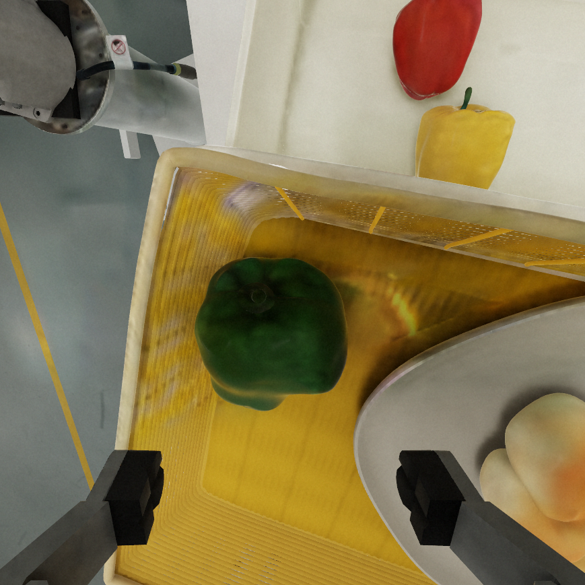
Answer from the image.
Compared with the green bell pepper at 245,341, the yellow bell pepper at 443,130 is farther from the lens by 122 mm.
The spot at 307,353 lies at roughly 138 mm from the camera.
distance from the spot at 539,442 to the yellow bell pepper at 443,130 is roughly 226 mm
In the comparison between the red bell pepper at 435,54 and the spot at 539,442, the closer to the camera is the spot at 539,442.
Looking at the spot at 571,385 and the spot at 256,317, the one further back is the spot at 571,385.
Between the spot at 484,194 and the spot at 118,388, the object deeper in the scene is the spot at 118,388.
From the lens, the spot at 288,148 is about 323 mm away.
